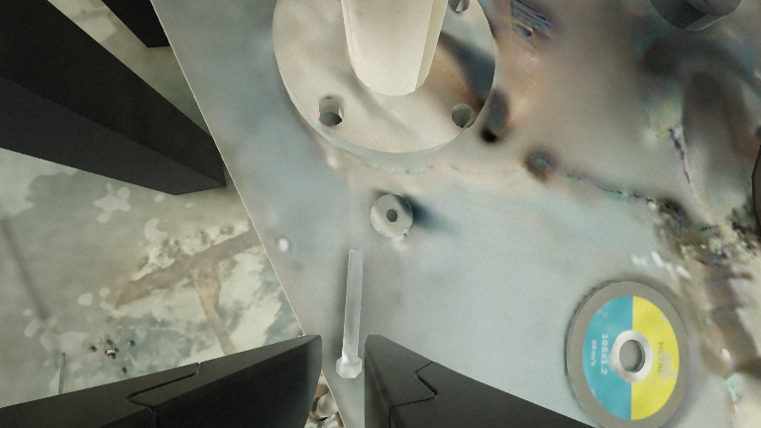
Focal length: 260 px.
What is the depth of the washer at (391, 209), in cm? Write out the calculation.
Real size ≈ 1.9 cm
Edges: (391, 194), (391, 237)
Apparent size = 237 - 194 = 43 px
Depth = focal length * real size / apparent size = 260 * 1.9 / 43 = 11.5 cm
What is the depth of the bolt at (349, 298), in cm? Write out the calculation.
Real size ≈ 4.8 cm
Edges: (348, 378), (350, 249)
Apparent size = sqrt((350 - 348)^2 + (378 - 249)^2) = 129 px
Depth = focal length * real size / apparent size = 260 * 4.8 / 129 = 9.7 cm
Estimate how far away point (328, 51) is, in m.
0.106
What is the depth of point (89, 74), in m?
0.359
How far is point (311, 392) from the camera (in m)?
0.064
